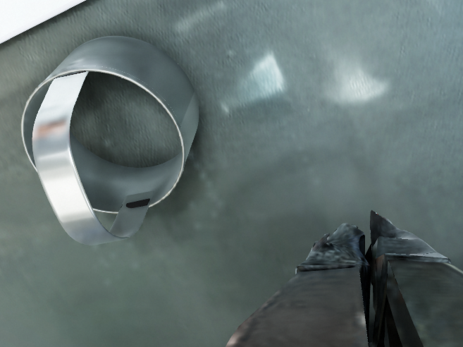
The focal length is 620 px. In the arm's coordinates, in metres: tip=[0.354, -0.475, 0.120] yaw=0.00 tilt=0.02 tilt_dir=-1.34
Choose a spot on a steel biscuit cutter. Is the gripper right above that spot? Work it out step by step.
Steel biscuit cutter: pixel (88, 177)
Spot straight below the gripper: (343, 75)
Offset right in the image: about -0.098 m
Offset up in the image: about -0.034 m
Image right, in the arm's axes = (cos(yaw), sin(yaw)) = (cos(0.00), sin(0.00)) = (1.000, 0.000)
Image up, in the arm's axes = (-sin(yaw), cos(yaw)) = (0.000, 1.000)
Move = offset right * image right + offset up * image up = -0.098 * (1.000, 0.000) + (-0.034) * (0.000, 1.000) = (-0.098, -0.034) m
Goal = tip + move = (0.354, -0.475) + (-0.098, -0.034) = (0.256, -0.509) m
Length of the move = sqrt((-0.098)^2 + (-0.034)^2) = 0.104 m
Lined up (within 0.02 m)? 0.104 >= 0.02, so no
